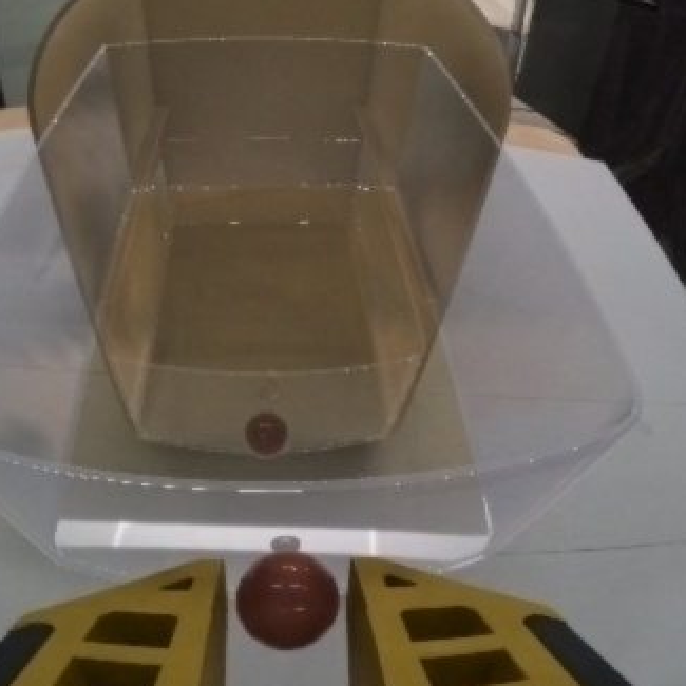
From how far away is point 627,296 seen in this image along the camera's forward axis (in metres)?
0.377

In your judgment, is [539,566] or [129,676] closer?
[129,676]

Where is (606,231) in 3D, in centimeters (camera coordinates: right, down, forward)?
(22.6, -9.5, 43.1)

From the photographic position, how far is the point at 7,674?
44 millimetres

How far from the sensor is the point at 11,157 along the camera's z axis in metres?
0.419

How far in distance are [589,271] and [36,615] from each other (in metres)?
0.411

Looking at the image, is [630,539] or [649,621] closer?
[649,621]

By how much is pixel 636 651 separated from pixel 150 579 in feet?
0.802

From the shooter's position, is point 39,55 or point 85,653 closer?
point 85,653

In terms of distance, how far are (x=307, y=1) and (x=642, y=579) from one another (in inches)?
13.01

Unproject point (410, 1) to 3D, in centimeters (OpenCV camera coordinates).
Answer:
(3.2, -13.8, 19.5)

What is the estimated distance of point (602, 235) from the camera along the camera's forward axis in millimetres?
426

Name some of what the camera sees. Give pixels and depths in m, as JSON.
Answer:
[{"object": "cream container", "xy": [155, 311], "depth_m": 0.169}]

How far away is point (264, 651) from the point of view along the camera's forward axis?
0.650 feet

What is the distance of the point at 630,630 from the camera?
0.714 ft

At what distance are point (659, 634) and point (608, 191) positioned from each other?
39.9cm

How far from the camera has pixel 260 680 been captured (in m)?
0.190

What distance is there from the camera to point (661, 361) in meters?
0.337
